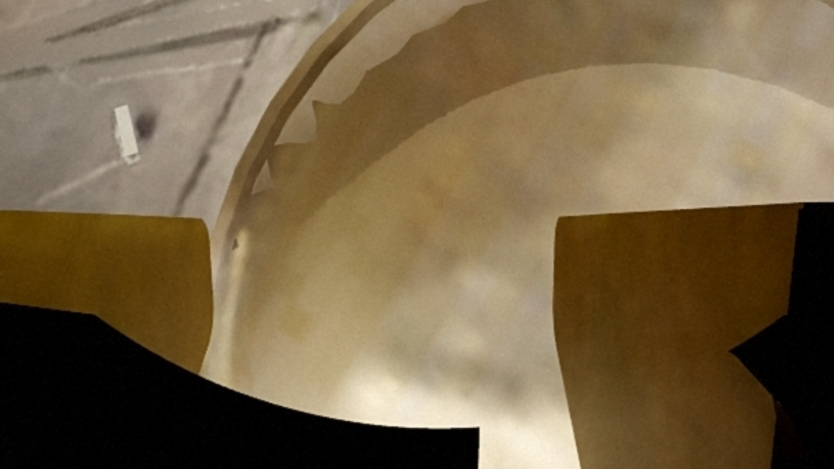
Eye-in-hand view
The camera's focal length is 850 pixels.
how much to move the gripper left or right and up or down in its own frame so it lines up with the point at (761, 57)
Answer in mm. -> Right by 72 mm, up by 11 mm.
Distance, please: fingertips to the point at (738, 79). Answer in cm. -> 10.2 cm.
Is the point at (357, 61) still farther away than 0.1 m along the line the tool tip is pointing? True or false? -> False.
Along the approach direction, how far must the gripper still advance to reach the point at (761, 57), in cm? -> 7.8 cm.
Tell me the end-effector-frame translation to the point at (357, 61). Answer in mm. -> Left by 8 mm, up by 12 mm, forward by 68 mm.
